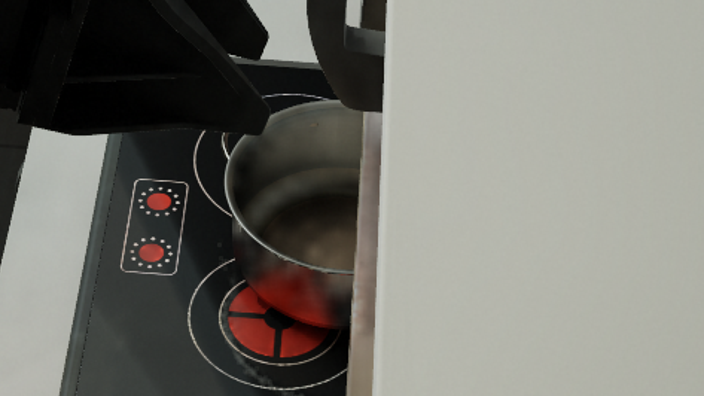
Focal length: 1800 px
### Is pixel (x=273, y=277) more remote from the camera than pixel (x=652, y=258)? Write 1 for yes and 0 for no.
1

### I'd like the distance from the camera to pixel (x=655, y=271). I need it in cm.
37.5 cm or so.

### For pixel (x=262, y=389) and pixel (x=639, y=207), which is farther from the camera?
I'd go with pixel (x=262, y=389).

